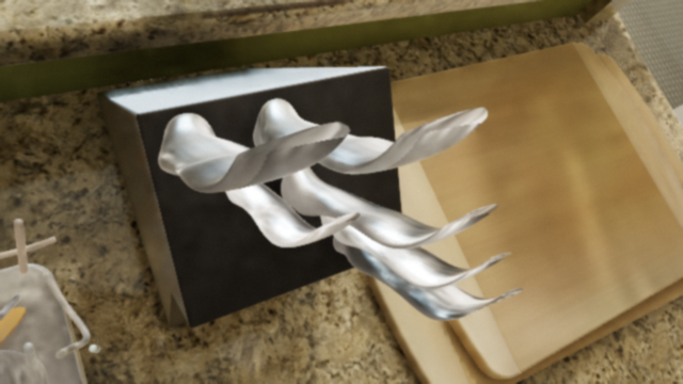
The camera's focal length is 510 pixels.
Q: Need the closer of the spot at [503, 297] and the spot at [335, 60] to the camera.
A: the spot at [503, 297]
Q: Are the camera and the spot at [148, 269] separated by more than 1000 mm? True or false?
A: false
Q: How far is the spot at [267, 365] away from the spot at [590, 191]?
A: 380 mm
Q: Please give distance of the spot at [148, 269] from the spot at [503, 297].
A: 299 mm
Q: Would you say the spot at [590, 191] or the spot at [267, 365] is farther from the camera?
A: the spot at [590, 191]
